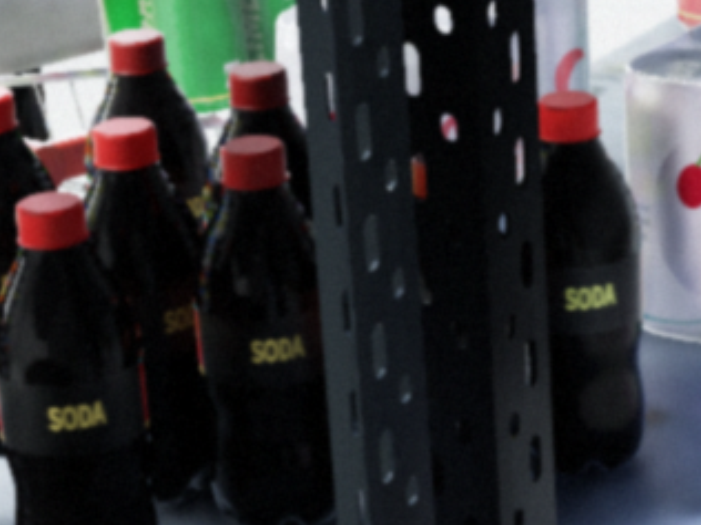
Question: How far away from the viewer does the dark soda bottle at (41,346) sit? (Unit: cm) Round it. Number only.
Answer: 109

Question: Which is the closer of the two, the spot at (105,240) or the spot at (382,286)?
Answer: spot at (382,286)

Question: Tell me the distance from the camera to the spot at (125,63). (Unit: cm) Round it. Number only.
Answer: 131

Question: Now determine: the spot at (194,249) or the spot at (356,114), which is farther from the camera?
Answer: spot at (194,249)

Question: how far away is the spot at (353,304) from the camera in this shot
(Unit: cm) Round it. Number only.
Answer: 89

Question: From this vantage point, how far off is the spot at (466,89)? (Unit: cm) Round it. Number only.
Answer: 93

